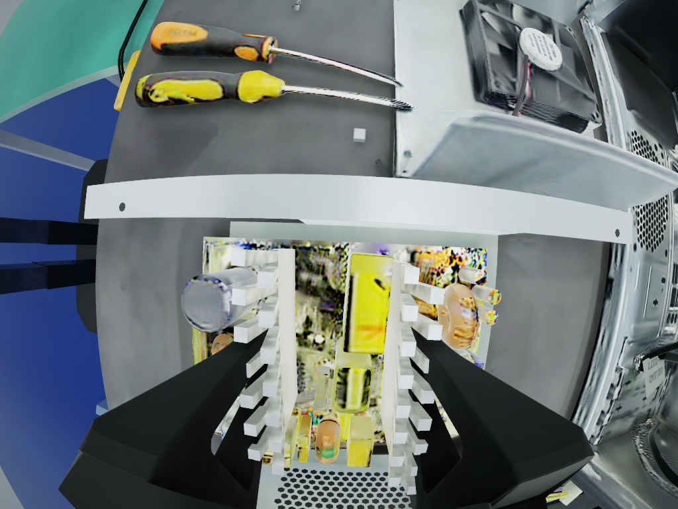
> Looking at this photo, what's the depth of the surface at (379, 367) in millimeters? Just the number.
133
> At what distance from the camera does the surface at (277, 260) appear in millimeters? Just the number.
97
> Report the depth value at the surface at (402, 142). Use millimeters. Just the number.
132
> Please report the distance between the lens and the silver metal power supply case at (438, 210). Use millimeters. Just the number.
53
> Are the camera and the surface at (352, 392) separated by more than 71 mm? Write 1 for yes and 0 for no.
1
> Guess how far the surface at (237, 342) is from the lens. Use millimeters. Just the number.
78
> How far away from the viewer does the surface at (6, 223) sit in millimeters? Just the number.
285
